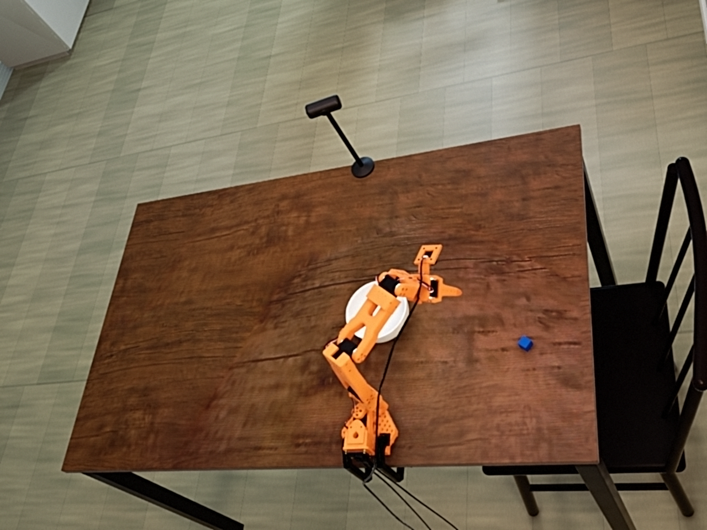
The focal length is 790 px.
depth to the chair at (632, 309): 177 cm.
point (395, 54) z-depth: 319 cm.
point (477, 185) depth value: 175 cm.
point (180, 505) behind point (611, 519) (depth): 40 cm.
